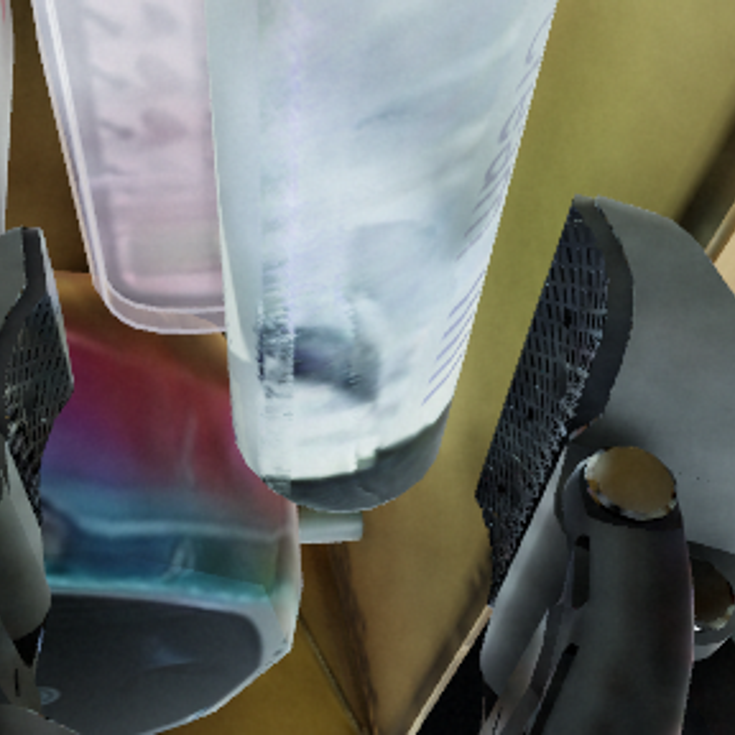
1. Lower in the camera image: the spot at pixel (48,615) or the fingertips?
In the camera image, the spot at pixel (48,615) appears lower than the fingertips.
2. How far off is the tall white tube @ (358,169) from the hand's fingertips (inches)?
The gap is 0.6 inches.
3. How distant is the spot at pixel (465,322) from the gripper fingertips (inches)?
roughly 2.2 inches
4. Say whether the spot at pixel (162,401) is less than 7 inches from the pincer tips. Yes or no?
yes
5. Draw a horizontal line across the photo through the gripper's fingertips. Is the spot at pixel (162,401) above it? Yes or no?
No.
